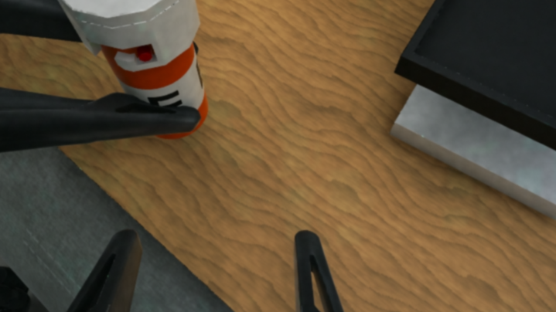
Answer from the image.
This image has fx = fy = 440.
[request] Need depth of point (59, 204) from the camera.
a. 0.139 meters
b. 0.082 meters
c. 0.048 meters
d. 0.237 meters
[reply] d.
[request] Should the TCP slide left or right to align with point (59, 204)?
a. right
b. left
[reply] b.
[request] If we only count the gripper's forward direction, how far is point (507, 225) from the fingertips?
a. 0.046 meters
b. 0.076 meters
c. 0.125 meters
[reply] a.
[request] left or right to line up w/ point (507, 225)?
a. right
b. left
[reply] a.
